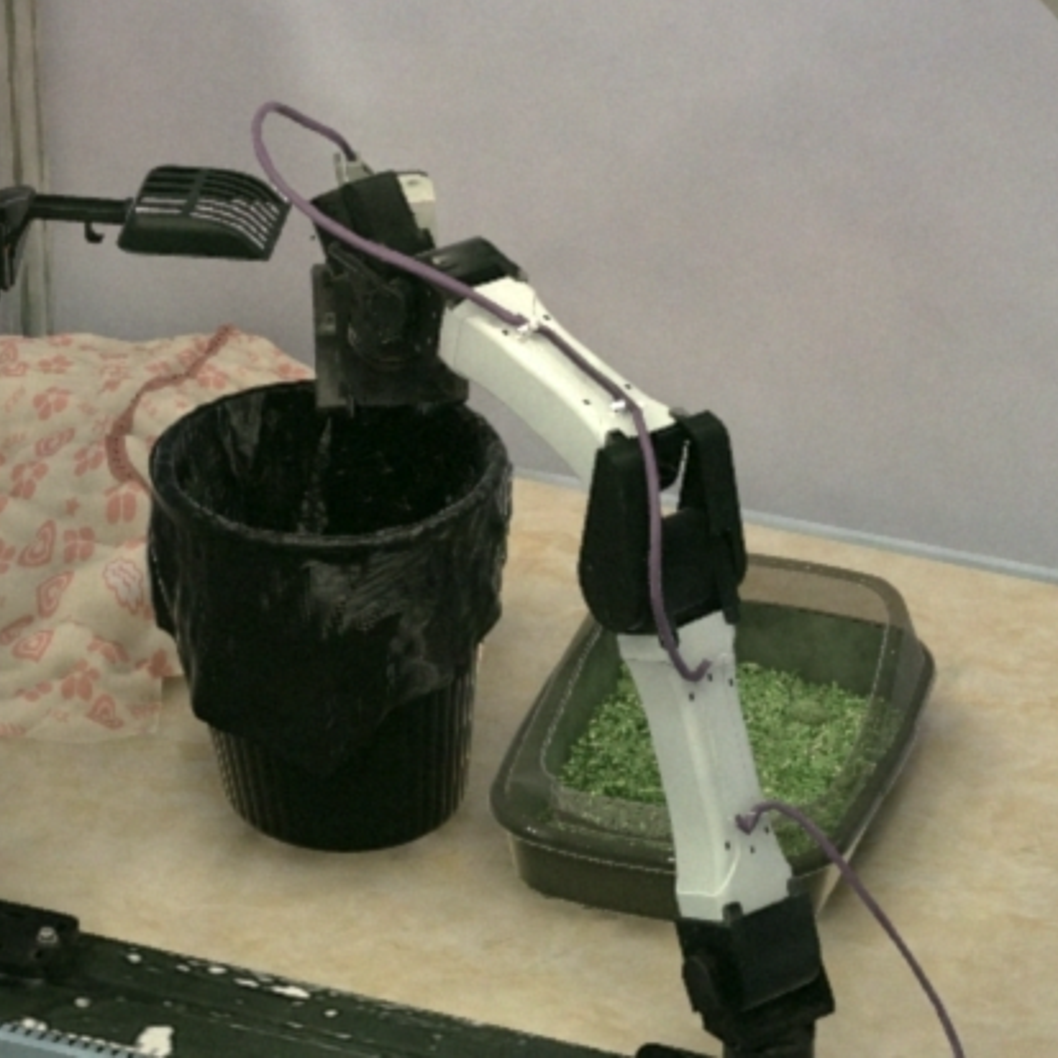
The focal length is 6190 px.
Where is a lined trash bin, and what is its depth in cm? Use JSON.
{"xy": [324, 616], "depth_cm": 421.5}
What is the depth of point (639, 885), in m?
4.26
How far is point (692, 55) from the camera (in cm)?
463.2
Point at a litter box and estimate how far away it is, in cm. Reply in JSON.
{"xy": [854, 631], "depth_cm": 450.9}
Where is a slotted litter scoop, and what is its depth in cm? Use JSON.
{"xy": [249, 190], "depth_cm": 441.2}
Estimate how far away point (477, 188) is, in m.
4.76
